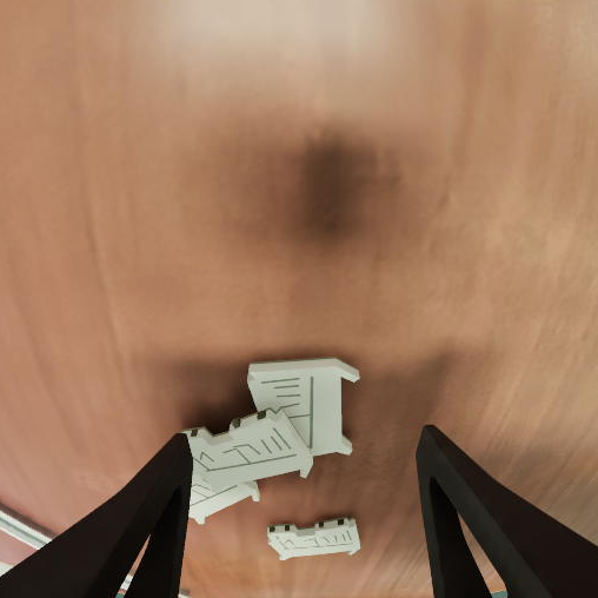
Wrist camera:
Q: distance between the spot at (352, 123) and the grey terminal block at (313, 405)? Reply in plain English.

The spot at (352, 123) and the grey terminal block at (313, 405) sit about 9.2 cm from each other.

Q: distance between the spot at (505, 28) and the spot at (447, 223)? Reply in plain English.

The spot at (505, 28) and the spot at (447, 223) sit about 5.9 cm from each other.

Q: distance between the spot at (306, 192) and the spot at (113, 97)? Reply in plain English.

The spot at (306, 192) and the spot at (113, 97) sit about 5.9 cm from each other.

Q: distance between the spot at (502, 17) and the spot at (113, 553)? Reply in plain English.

The spot at (502, 17) and the spot at (113, 553) sit about 15.1 cm from each other.

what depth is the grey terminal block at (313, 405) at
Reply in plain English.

In this image, the depth of the grey terminal block at (313, 405) is roughly 14.3 cm.

